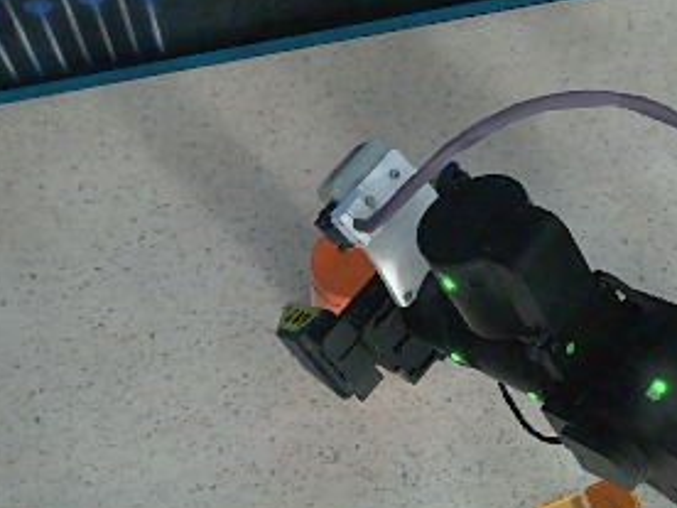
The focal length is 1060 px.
**Question:** what is distance of the surface at column 219, row 128 to the camera
Use meters.
**Answer:** 0.833 meters

**Question:** what is distance of the surface at column 47, row 298 to the camera
Use meters.
**Answer:** 0.787 meters

**Question:** what is distance of the surface at column 325, row 227 to the camera
Use meters.
**Answer:** 0.565 meters

